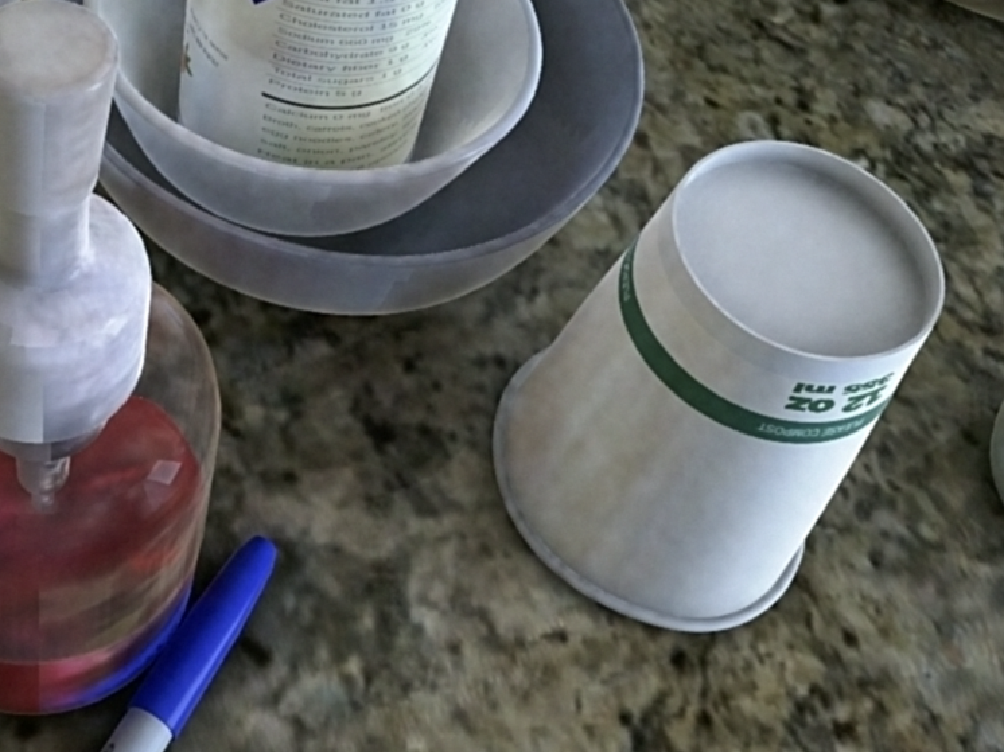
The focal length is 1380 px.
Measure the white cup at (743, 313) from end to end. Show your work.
Physical span ≈ 13.0 cm
Edges: (586, 595), (833, 153)
Apparent span = √((833 − 586)² + (595 − 153)²) = 506 px
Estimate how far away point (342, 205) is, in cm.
36.1
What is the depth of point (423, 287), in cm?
35.1
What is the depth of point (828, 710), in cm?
35.2
